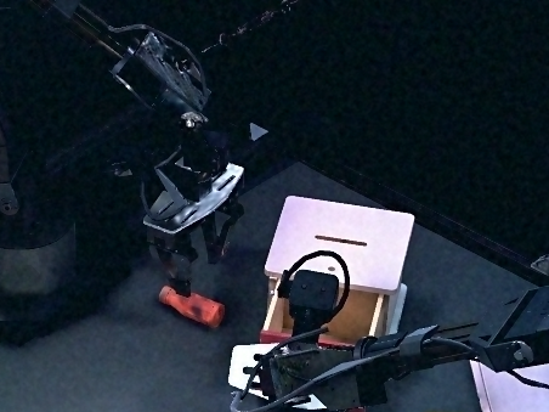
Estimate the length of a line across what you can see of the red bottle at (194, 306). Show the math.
True span ≈ 7.9 cm
Endpoints: (160, 291), (222, 318)
Span in pixels = √((222 - 160)² + (318 - 291)²) = 68 px
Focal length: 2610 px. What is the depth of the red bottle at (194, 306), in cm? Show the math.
Depth = focal length × true span / span in pixels = 2610 × 7.9 / 68 = 303.2 cm
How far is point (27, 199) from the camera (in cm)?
294.1
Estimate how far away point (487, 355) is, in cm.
240.9
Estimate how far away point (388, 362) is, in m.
2.514
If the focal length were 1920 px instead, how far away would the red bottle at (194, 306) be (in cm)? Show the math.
Depth = focal length × true span / span in pixels = 1920 × 7.9 / 68 = 223.1 cm
